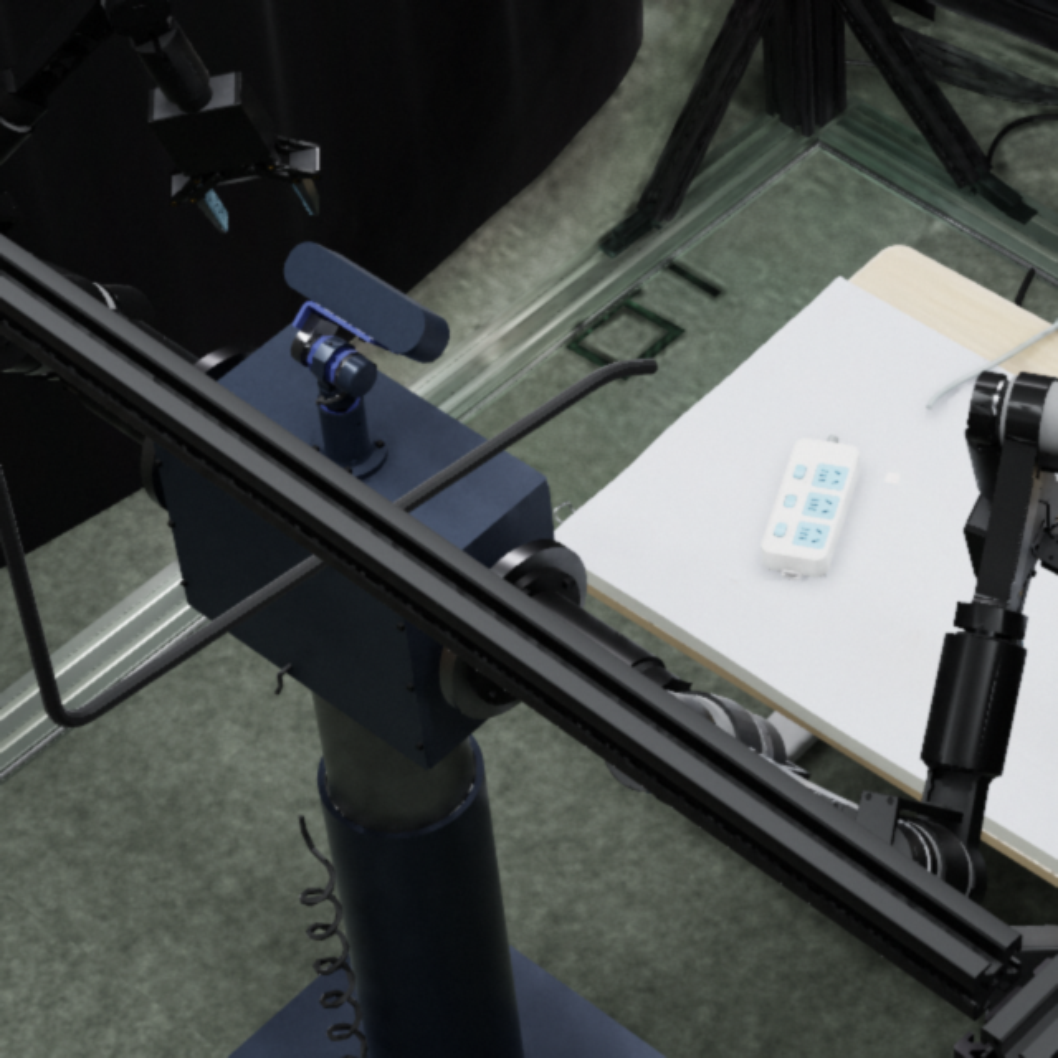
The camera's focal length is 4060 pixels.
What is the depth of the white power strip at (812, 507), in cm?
423.2
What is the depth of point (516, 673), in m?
2.349
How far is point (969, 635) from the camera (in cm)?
322.6
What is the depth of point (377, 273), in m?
5.340
